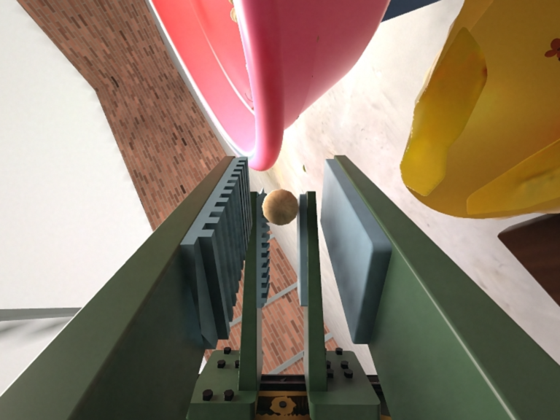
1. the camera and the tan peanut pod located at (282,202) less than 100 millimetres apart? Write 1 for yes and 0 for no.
1
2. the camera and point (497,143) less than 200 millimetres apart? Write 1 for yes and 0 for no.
0
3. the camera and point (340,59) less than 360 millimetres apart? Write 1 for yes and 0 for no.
1
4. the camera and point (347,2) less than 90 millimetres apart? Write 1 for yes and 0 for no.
0
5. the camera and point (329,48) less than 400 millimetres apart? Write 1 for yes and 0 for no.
1
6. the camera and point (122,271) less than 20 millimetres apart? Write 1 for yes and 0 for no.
0
